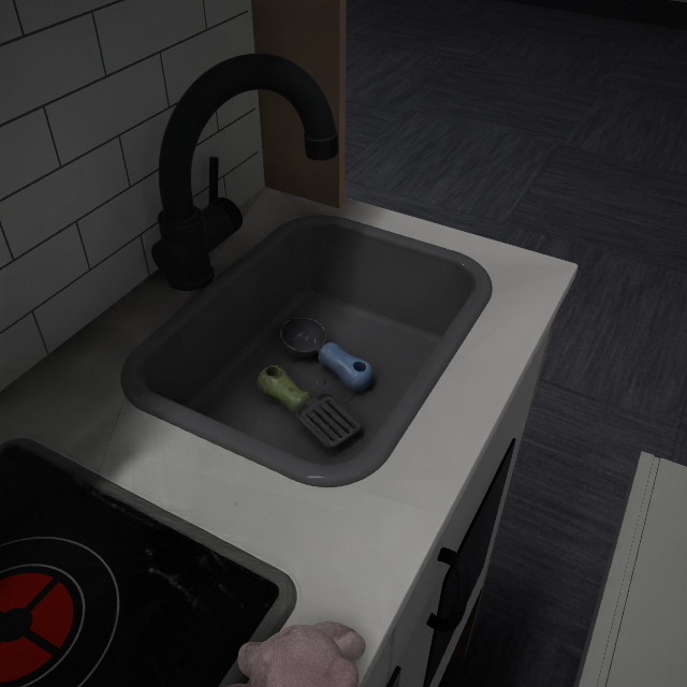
Q1. Camera distance of the blue handled spoon at pixel (310, 334)?
A1. approx. 21.6 inches

Q2. Find the real distance, not the image one, between the blue handled spoon at pixel (310, 334) and the green handled grey spatula at pixel (305, 403).
A2. approx. 3.3 inches

Q3. What's the distance to the green handled grey spatula at pixel (305, 403) from the camera position?
A3. approx. 18.9 inches

Q4. Is point (487, 183) farther from the camera than point (243, 382), or is it the other way around?
A4. point (487, 183)

Q5. Find the depth of point (463, 458).
A5. approx. 15.2 inches

Q6. Point (223, 596) is how far from the camera?
A6. approx. 12.6 inches

Q7. From the camera, how far is point (175, 396)?
A7. approx. 18.9 inches

Q8. how about point (369, 392), is it farther than 8 inches from the camera
A8. yes

